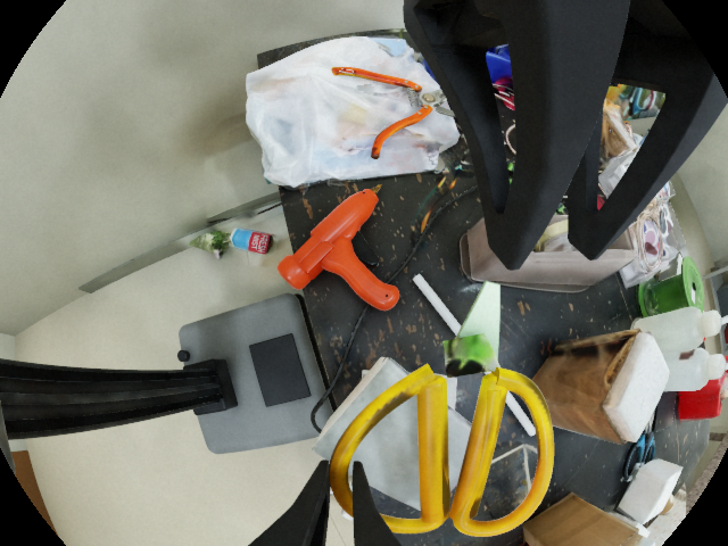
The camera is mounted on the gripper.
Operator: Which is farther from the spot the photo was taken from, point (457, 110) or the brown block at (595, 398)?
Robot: brown block at (595, 398)
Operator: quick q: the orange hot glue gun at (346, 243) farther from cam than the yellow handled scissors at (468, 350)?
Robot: yes
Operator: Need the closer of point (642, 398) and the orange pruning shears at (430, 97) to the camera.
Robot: point (642, 398)
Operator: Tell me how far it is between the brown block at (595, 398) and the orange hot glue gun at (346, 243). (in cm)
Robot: 28
